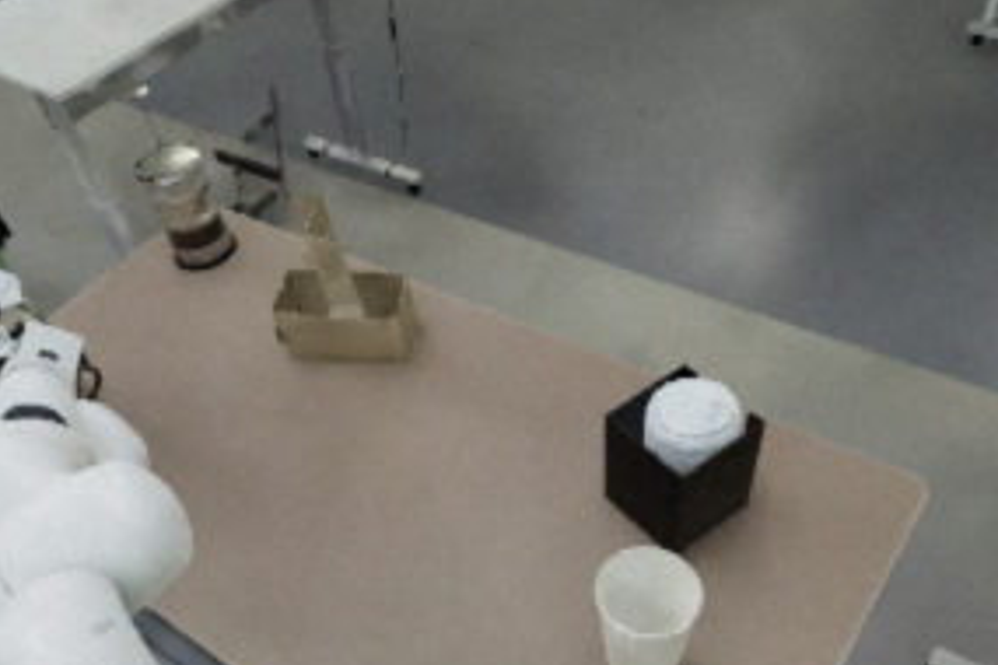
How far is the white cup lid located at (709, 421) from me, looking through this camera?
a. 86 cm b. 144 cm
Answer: a. 86 cm
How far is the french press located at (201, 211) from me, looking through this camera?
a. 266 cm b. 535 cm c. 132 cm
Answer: c. 132 cm
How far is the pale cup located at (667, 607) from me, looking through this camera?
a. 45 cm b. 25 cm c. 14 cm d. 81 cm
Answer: d. 81 cm
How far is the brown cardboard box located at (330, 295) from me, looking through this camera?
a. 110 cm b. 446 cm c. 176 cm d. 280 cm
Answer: a. 110 cm
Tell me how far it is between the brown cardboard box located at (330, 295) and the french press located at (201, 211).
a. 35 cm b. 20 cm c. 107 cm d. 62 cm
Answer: a. 35 cm
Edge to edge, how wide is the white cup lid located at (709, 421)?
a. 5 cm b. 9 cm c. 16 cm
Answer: b. 9 cm
